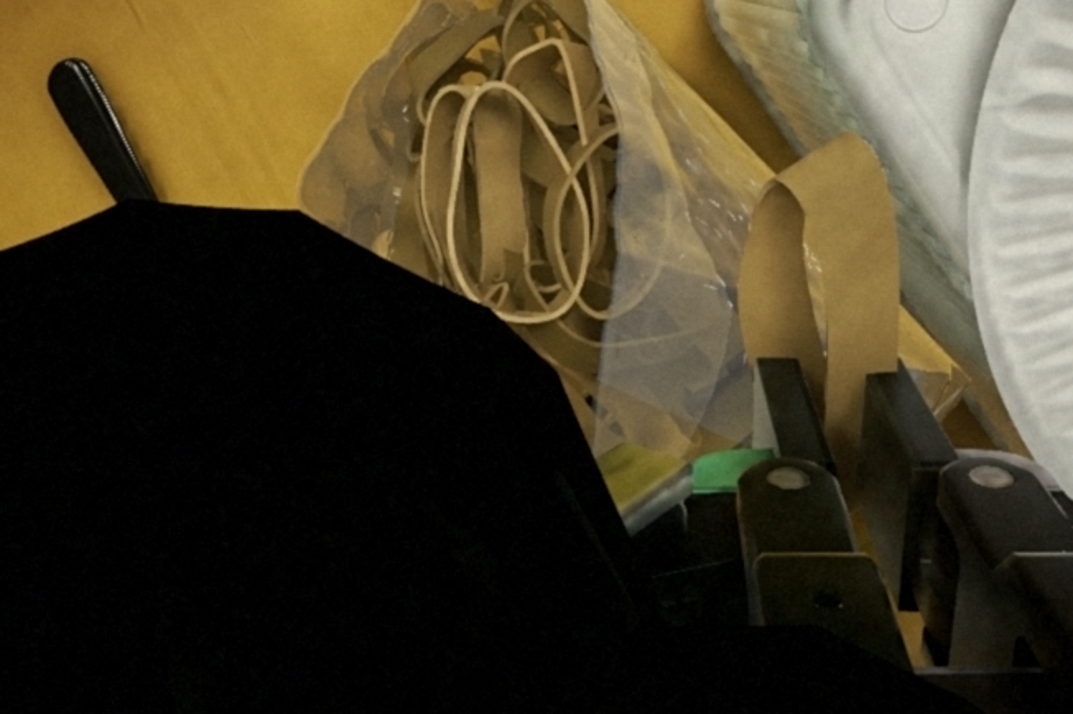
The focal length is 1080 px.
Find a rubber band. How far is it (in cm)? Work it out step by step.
Pixel: (859, 308)
Opposite edges: (740, 323), (898, 323)
Size in the image = 898 − 740 = 158 px
Actual size ≈ 2.5 cm
Depth = focal length × actual size / size in the image = 1080 × 2.5 / 158 = 17.1 cm
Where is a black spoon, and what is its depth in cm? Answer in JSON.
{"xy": [73, 91], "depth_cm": 37.8}
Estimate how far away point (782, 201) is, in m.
0.165
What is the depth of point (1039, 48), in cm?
20.6
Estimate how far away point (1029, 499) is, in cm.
12.1
